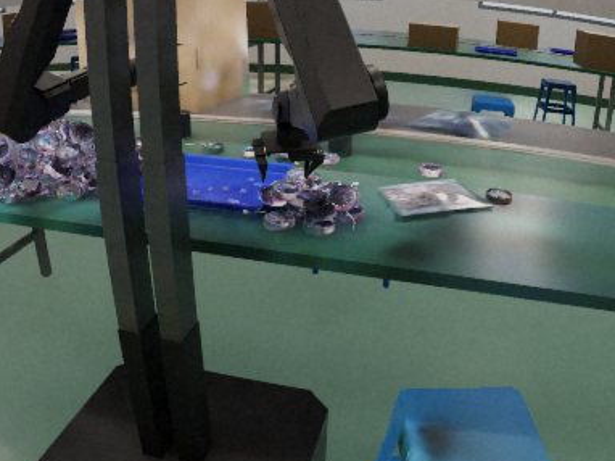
The blue stool @ (469, 453) is it farther from camera than point (70, 173)? True or false?
False

depth check: point (306, 445) vs point (610, 165), which is farther
Point (610, 165)

I want to know how far point (372, 200) is from the camera. [centimeters] Round it. Spell it out.
One hundred thirty-one centimetres

Need depth of point (105, 213) from the camera. [centimeters] Round it. Spell it out.
Ninety-nine centimetres

Distance of point (438, 226) from the lens, in centimeters? Round it. Spell it out.
One hundred twenty centimetres

Work out how far point (578, 231) is from the camera's viewpoint. [centimeters] Round it. Spell it out.
One hundred eighteen centimetres

